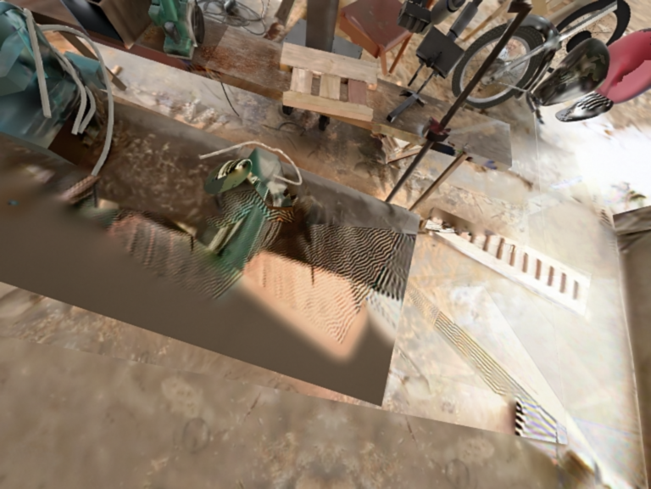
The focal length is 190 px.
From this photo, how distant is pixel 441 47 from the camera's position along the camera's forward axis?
761 millimetres

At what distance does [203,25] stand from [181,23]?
9.8cm

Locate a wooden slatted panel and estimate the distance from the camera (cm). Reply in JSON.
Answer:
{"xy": [299, 59], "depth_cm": 91.4}

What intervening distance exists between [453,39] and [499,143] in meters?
0.560

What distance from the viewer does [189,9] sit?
80.1 centimetres

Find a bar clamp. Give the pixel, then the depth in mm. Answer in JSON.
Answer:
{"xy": [521, 8], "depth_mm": 711}

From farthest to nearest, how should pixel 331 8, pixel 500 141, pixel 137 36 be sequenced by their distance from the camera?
1. pixel 331 8
2. pixel 500 141
3. pixel 137 36

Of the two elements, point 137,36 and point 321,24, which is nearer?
point 137,36

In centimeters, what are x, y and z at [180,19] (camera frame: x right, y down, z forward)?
(-59.3, -92.3, 79.6)

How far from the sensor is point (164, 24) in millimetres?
801

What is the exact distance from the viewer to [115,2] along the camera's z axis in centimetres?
73.5

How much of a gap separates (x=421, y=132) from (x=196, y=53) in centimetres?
109.4

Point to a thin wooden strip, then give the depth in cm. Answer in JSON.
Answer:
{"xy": [442, 178], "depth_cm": 107.8}

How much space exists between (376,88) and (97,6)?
43.98 inches

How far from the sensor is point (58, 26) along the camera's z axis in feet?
1.775

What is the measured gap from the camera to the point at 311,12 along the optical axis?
1.121m

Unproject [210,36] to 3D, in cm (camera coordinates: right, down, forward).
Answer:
(-53.6, -97.0, 90.5)

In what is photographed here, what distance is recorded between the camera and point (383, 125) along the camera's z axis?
3.046 ft

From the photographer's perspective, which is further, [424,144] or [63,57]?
[424,144]

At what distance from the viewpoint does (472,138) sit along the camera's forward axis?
39.11 inches
